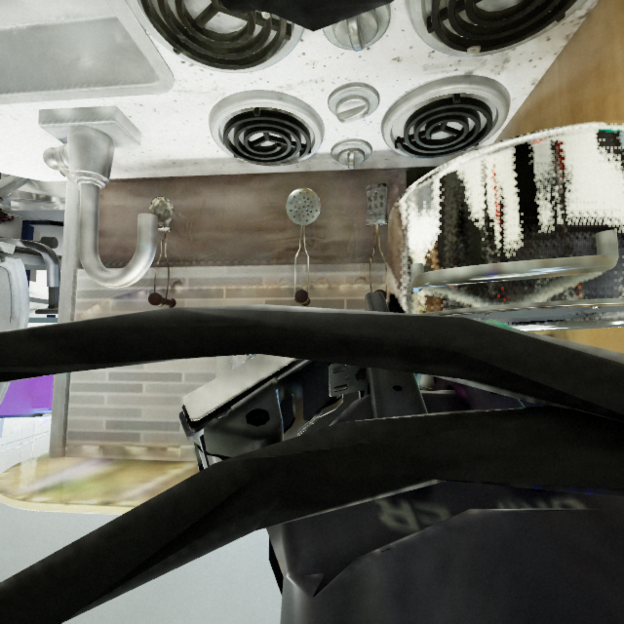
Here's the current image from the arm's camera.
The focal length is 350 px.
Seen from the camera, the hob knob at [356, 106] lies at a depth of 14.4in.
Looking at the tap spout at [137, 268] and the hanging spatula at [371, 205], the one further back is the hanging spatula.
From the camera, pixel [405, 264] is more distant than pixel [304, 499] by 4.9in.
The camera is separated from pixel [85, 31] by 13.9in.
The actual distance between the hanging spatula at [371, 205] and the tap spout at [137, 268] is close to 11.2in.
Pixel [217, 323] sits 1.0in from the camera.
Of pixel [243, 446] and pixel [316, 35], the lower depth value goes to pixel [243, 446].
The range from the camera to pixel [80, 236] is 15.5in.
